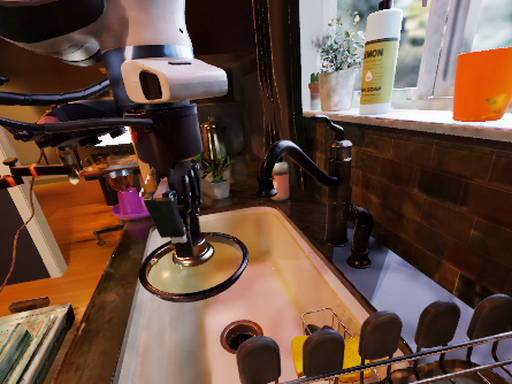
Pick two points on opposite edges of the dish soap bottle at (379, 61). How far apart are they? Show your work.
Real size ≈ 6.0 cm
Endpoints: (363, 59), (395, 63)
Size in the image = √((395 − 363)² + (63 − 59)²) = 32 px
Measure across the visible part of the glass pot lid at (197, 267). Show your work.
Real size ≈ 15.2 cm
Endpoints: (140, 267), (246, 267)
Size in the image = 246 − 140 = 106 px
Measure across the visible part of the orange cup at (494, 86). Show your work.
Real size ≈ 8.6 cm
Endpoints: (494, 48), (494, 120)
Size in the image = 120 − 48 = 72 px
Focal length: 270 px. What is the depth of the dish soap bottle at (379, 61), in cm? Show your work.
Distance = focal length × real size ÷ size in the image = 270 × 6.0 ÷ 32 = 50.6 cm
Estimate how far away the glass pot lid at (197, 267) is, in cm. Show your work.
Distance = focal length × real size ÷ size in the image = 270 × 15.2 ÷ 106 = 38.7 cm
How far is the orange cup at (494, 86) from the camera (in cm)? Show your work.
Distance = focal length × real size ÷ size in the image = 270 × 8.6 ÷ 72 = 32.2 cm
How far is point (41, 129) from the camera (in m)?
0.202
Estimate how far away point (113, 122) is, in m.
0.234
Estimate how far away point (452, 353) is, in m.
0.367
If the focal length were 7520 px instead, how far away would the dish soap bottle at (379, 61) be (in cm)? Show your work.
Distance = focal length × real size ÷ size in the image = 7520 × 6.0 ÷ 32 = 1410.0 cm
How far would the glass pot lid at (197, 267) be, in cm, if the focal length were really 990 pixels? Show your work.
Distance = focal length × real size ÷ size in the image = 990 × 15.2 ÷ 106 = 142.0 cm
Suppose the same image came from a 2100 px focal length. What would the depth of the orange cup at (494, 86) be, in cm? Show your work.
Distance = focal length × real size ÷ size in the image = 2100 × 8.6 ÷ 72 = 250.8 cm
